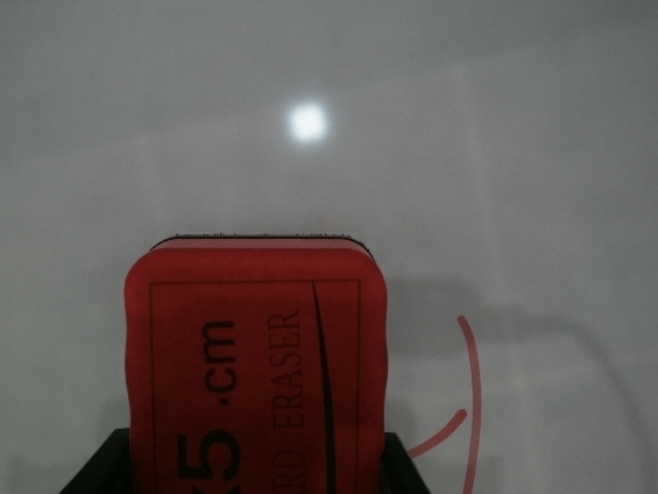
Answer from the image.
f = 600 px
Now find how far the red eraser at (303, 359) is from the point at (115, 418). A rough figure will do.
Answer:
0.11m.
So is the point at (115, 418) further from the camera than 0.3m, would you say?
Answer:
No.
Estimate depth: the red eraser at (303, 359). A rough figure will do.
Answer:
0.13m.
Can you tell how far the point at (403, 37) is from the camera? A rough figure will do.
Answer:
0.20m.
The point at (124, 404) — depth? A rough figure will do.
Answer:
0.21m.
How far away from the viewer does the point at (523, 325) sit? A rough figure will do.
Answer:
0.21m.
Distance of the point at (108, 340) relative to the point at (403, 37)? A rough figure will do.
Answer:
0.14m.
